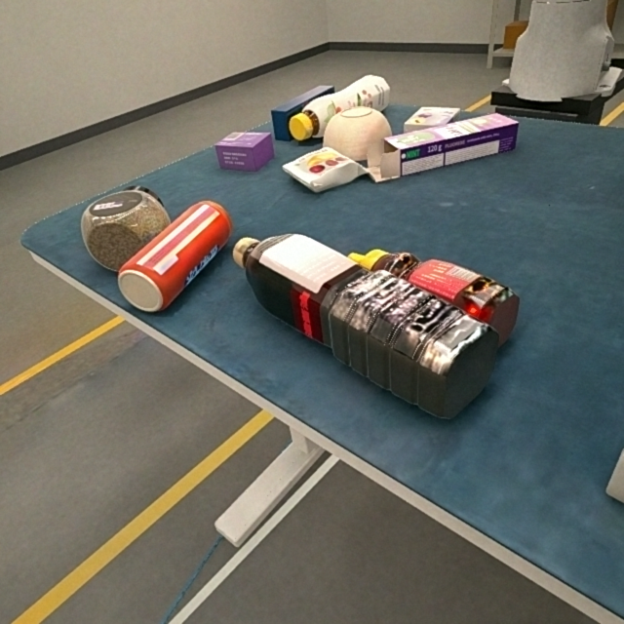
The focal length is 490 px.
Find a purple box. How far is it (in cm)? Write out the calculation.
Location: (229, 150)
Opposite edges: (216, 152), (273, 152)
Size in the image = 273 − 216 = 57 px
True size ≈ 9.2 cm
Distance = focal length × true size / size in the image = 490 × 9.2 / 57 = 79.1 cm
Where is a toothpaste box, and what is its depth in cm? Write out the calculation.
Location: (390, 154)
Opposite edges: (367, 163), (517, 129)
Size in the image = √((517 − 367)² + (163 − 129)²) = 154 px
True size ≈ 21.6 cm
Distance = focal length × true size / size in the image = 490 × 21.6 / 154 = 68.7 cm
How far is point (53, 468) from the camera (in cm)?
124.1
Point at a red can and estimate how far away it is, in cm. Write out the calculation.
Location: (210, 227)
Opposite edges: (157, 236), (195, 274)
Size in the image = √((195 − 157)² + (274 − 236)²) = 54 px
True size ≈ 5.5 cm
Distance = focal length × true size / size in the image = 490 × 5.5 / 54 = 49.9 cm
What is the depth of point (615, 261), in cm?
46.8
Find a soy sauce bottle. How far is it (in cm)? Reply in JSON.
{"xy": [393, 337], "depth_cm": 32.7}
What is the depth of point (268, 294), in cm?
42.4
